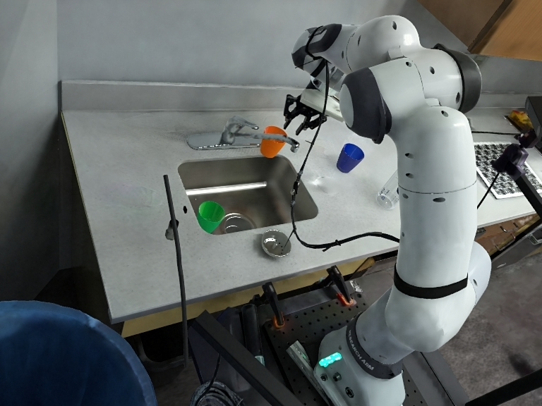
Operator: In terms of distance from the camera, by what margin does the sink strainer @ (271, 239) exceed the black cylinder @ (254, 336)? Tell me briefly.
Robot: Roughly 0.21 m farther from the camera.
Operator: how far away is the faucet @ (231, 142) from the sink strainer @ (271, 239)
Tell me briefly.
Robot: Close to 0.35 m.
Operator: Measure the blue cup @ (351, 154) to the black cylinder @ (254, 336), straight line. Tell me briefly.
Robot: Roughly 0.76 m in a straight line.
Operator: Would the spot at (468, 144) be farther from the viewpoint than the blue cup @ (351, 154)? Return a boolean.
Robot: False
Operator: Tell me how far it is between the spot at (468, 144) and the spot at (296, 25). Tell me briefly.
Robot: About 0.87 m, straight-line.
